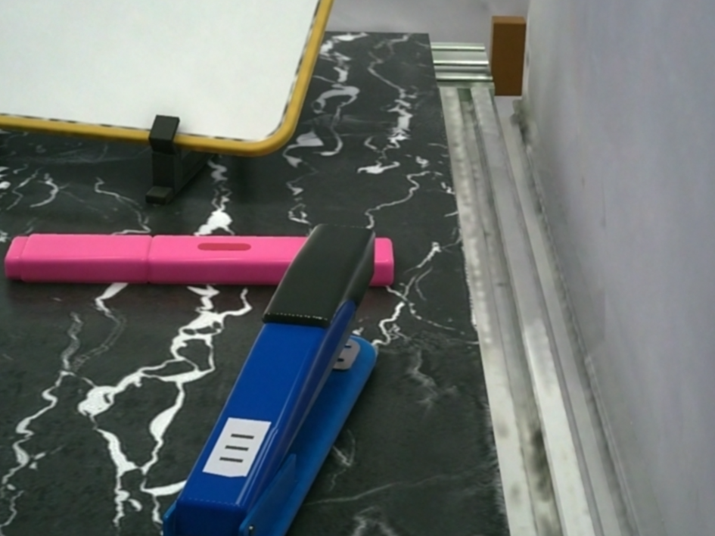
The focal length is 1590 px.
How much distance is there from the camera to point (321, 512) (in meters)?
0.51

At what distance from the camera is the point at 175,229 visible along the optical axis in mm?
709

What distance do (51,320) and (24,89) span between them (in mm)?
176

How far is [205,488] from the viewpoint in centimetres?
46.5

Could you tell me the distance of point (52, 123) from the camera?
74.7 cm

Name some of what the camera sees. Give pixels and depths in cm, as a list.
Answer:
- blue stapler (284, 403): 49.2 cm

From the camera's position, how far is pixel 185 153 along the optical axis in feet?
2.60

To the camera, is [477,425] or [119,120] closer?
[477,425]

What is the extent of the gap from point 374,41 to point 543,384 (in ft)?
1.33

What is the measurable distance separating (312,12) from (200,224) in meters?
0.13

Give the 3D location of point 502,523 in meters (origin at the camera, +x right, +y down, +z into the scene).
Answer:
(0.046, 0.081, 0.506)

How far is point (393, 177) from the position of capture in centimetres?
77.0

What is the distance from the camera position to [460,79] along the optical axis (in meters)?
0.95

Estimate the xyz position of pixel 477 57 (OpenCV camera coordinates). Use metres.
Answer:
(0.074, -0.131, 0.987)

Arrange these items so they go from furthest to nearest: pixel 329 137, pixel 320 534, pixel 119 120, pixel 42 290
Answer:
pixel 329 137
pixel 119 120
pixel 42 290
pixel 320 534

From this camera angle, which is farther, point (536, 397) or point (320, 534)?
point (536, 397)

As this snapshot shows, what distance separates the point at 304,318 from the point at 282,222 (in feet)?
0.66

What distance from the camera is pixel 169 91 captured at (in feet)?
2.46
